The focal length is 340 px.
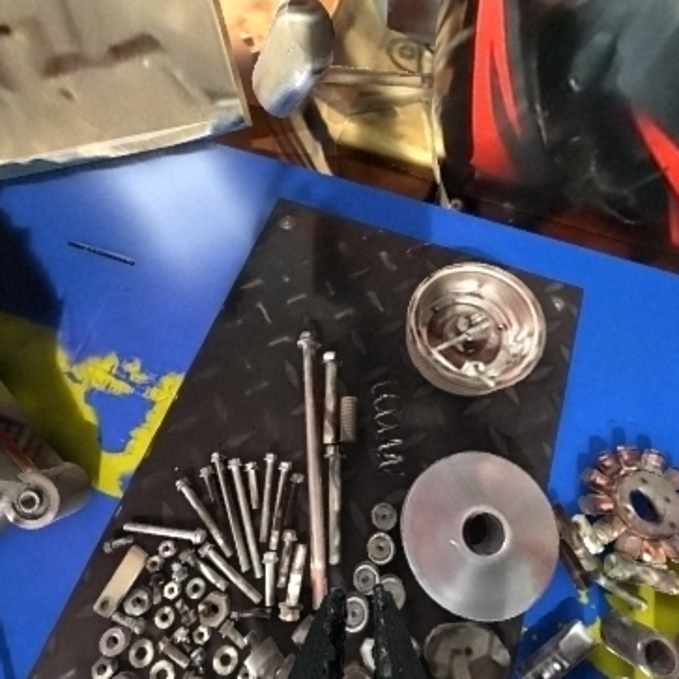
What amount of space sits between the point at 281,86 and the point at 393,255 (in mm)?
171

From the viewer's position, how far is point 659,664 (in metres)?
0.17

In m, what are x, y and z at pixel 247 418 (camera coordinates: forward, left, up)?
(0.282, 0.074, -0.073)

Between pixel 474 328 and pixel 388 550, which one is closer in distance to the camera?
pixel 388 550

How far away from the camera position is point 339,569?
228 millimetres

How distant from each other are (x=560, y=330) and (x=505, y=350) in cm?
6.2

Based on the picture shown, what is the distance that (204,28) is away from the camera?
22.4 centimetres

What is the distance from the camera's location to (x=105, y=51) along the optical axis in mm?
230

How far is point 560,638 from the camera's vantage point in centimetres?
19.1

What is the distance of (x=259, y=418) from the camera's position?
0.28m

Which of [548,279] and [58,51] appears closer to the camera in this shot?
[58,51]

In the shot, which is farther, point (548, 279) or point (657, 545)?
point (548, 279)

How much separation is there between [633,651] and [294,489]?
24.7 cm

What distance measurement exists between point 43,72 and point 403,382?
300mm

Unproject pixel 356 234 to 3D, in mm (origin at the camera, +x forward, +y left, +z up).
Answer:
(355, -22, 95)

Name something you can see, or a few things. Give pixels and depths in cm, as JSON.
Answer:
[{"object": "silver pulley cone", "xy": [519, 547], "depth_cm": 19.5}]

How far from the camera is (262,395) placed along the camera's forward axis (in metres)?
0.29

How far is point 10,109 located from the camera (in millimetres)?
242
